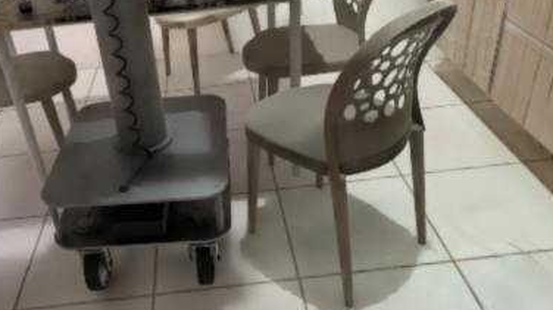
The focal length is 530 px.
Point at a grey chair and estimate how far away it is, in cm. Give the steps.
Position in the image: (300, 127)
Edges: (245, 133), (423, 157)
Size in the image = sqrt((423 - 245)**2 + (157 - 133)**2) = 180 px
Physical size ~ 54.6 cm
Depth = focal length * physical size / size in the image = 530 * 54.6 / 180 = 160.8 cm
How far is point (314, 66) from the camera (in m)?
1.970
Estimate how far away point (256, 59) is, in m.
2.074
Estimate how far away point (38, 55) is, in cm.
229.1
